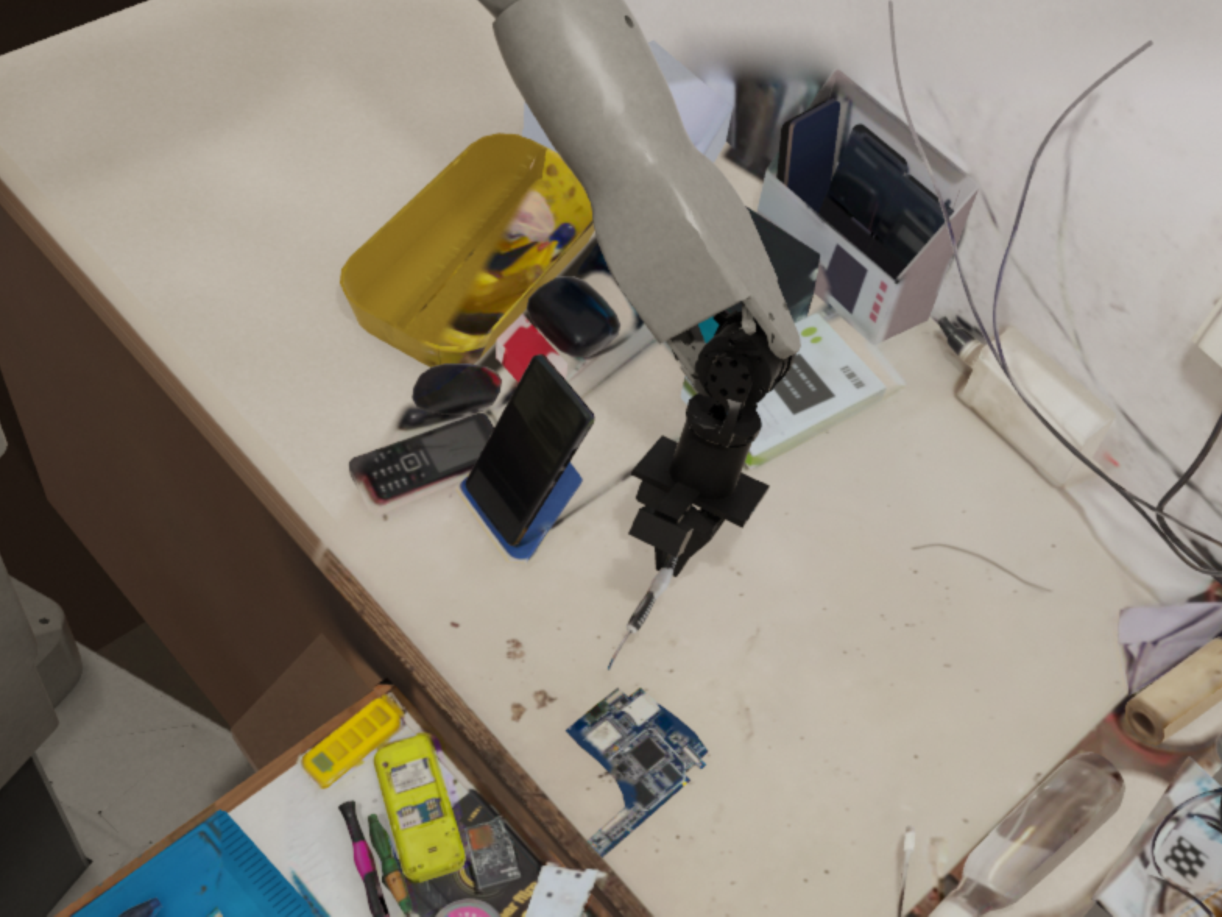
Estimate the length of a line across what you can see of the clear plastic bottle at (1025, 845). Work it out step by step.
True size ~ 5.4 cm
Opposite edges: (1002, 820), (1050, 871)
Apparent size = sqrt((1050 - 1002)**2 + (871 - 820)**2) = 70 px
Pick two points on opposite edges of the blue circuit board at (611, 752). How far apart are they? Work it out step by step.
True size ~ 10.0 cm
Opposite edges: (580, 717), (659, 807)
Apparent size = sqrt((659 - 580)**2 + (807 - 717)**2) = 120 px
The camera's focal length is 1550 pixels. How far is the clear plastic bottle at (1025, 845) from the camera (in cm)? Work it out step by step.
Depth = focal length * true size / apparent size = 1550 * 5.4 / 70 = 119.6 cm
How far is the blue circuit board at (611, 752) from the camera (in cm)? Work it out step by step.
Depth = focal length * true size / apparent size = 1550 * 10.0 / 120 = 129.2 cm
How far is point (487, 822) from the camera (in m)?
1.21
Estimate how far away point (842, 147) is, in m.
1.58
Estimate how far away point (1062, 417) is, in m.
1.47
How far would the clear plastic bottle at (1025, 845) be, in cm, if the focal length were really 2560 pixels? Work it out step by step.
Depth = focal length * true size / apparent size = 2560 * 5.4 / 70 = 197.5 cm
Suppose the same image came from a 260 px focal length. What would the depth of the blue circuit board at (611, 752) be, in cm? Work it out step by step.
Depth = focal length * true size / apparent size = 260 * 10.0 / 120 = 21.7 cm
